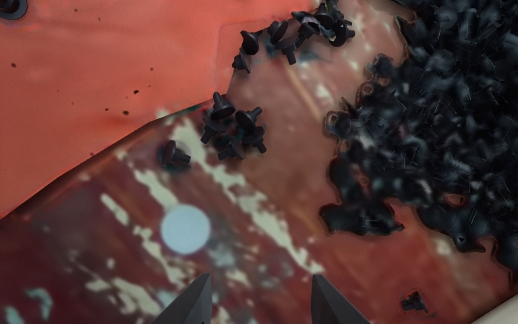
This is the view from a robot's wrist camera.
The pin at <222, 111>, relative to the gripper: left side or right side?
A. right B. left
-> B. left
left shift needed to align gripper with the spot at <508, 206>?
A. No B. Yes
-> A. No
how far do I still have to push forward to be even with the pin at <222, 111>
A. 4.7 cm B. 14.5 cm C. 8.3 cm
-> C. 8.3 cm
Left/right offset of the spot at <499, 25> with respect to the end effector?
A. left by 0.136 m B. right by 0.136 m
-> B. right by 0.136 m
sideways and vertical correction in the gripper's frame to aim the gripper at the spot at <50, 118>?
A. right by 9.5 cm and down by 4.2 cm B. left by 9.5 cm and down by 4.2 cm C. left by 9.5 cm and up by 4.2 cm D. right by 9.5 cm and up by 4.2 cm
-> C. left by 9.5 cm and up by 4.2 cm
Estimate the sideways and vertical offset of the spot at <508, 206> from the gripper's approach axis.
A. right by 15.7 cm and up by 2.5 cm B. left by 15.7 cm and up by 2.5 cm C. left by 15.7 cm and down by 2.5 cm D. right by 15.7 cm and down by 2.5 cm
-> D. right by 15.7 cm and down by 2.5 cm
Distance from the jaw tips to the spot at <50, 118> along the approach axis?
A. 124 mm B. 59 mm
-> B. 59 mm
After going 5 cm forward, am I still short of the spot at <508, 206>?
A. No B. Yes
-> B. Yes
